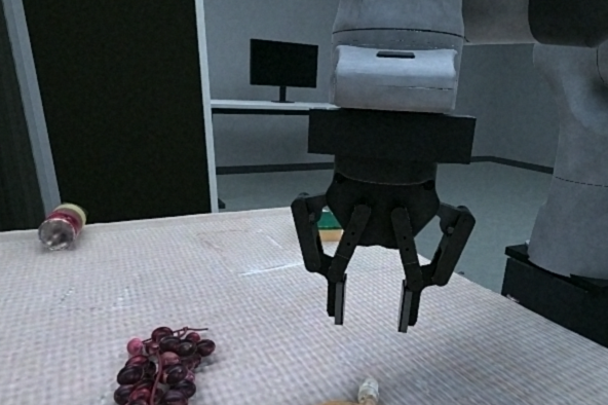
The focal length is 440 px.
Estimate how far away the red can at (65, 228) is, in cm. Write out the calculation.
Actual span ≈ 5.7 cm
Endpoints: (50, 213), (75, 238)
Apparent span = √((75 - 50)² + (238 - 213)²) = 35 px
Distance from the camera = focal length × actual span / apparent span = 440 × 5.7 / 35 = 71.7 cm
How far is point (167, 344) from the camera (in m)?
0.399
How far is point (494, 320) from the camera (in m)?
0.535
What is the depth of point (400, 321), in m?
0.343
